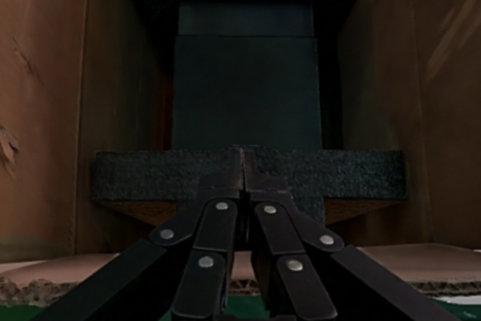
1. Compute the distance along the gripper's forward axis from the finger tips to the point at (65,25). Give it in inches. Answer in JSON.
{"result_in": 6.0}
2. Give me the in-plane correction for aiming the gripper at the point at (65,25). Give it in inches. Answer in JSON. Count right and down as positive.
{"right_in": -5.1, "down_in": -1.7}
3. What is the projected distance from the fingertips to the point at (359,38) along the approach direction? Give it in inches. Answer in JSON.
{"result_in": 12.7}
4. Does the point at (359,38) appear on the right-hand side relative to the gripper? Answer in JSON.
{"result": true}
